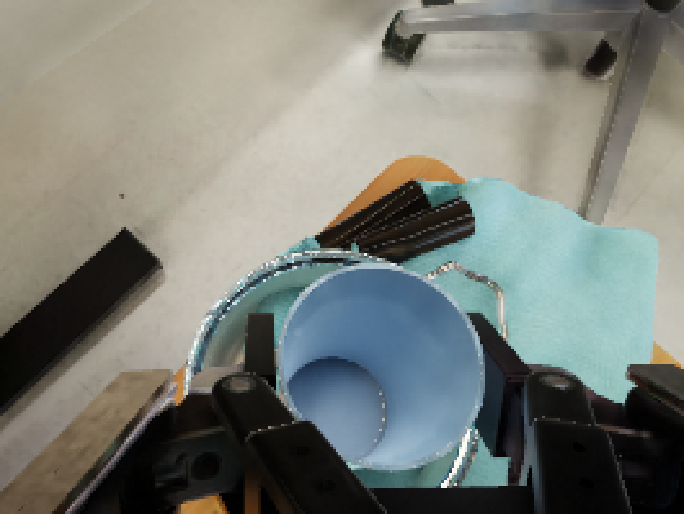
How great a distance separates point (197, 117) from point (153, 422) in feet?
2.846

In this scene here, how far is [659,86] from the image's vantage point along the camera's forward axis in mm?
1101

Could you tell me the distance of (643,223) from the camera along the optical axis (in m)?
1.000

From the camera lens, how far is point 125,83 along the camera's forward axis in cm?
91.5

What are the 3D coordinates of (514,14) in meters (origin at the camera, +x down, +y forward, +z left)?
(-0.330, 0.917, -0.224)

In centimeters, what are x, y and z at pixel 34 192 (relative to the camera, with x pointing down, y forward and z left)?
(-8.5, 82.8, 44.1)

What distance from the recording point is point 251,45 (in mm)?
981

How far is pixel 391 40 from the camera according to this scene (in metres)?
0.982

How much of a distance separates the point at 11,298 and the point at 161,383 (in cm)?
77.8

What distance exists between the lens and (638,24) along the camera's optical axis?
908mm

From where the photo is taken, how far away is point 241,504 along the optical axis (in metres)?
0.118

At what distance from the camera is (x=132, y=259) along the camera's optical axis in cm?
77.7
